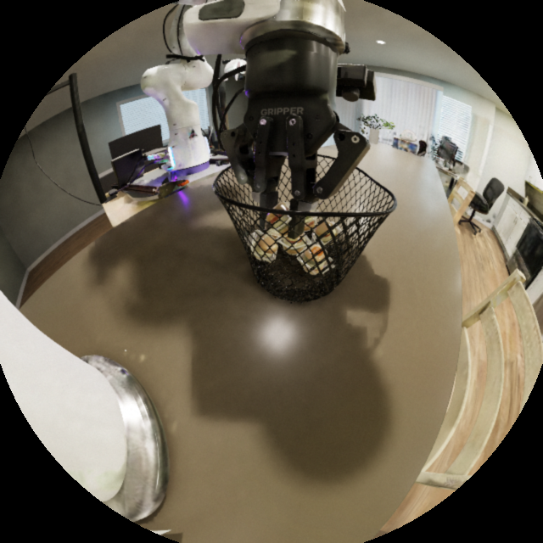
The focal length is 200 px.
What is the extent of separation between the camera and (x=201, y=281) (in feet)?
0.746

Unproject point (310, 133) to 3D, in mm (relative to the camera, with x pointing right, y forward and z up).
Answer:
(29, 118, 101)

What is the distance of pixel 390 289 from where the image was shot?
0.206 metres

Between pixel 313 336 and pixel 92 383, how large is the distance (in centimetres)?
19.2

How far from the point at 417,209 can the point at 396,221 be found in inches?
4.88

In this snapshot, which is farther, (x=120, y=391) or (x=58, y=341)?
(x=58, y=341)

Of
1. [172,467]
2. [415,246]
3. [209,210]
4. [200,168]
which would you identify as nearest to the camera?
[172,467]

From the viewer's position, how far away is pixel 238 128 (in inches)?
5.98

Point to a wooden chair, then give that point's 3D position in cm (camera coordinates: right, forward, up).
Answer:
(486, 316), at (50.5, 25.4, -10.7)

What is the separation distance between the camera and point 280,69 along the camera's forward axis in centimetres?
8.0

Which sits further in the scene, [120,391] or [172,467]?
[120,391]

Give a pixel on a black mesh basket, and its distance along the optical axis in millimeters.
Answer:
[340, 264], 157 millimeters

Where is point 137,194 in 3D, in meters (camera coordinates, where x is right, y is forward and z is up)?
(-0.440, 0.508, 0.251)

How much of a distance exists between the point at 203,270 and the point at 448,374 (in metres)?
0.309

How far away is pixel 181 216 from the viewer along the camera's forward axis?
0.351 metres

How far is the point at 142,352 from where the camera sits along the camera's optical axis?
159 millimetres

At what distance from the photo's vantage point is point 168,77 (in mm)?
314

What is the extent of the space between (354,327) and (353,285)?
5.5 cm

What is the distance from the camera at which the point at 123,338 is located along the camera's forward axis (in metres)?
0.169
